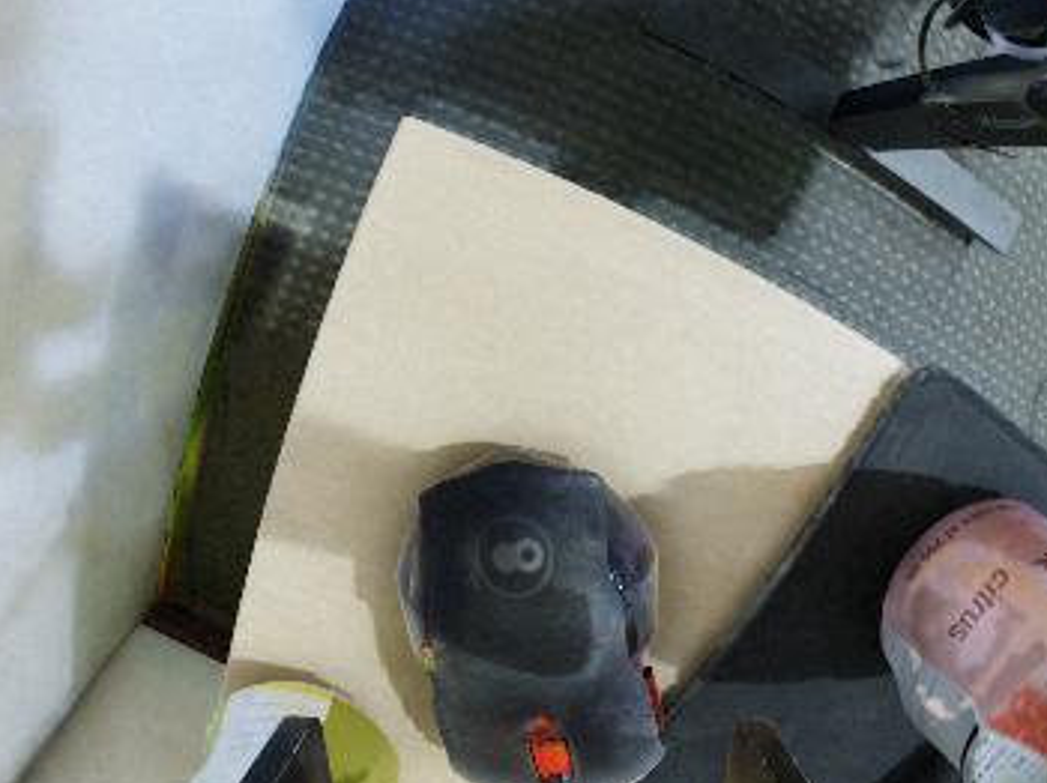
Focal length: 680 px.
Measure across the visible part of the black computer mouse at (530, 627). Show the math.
Actual size: about 6.3 cm
Edge pixels: (410, 632), (657, 623)
Size in pixels = sqrt((657 - 410)^2 + (632 - 623)^2) = 247 px
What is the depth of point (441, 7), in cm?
76.3
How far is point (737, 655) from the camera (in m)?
0.194
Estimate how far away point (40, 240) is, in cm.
41.5
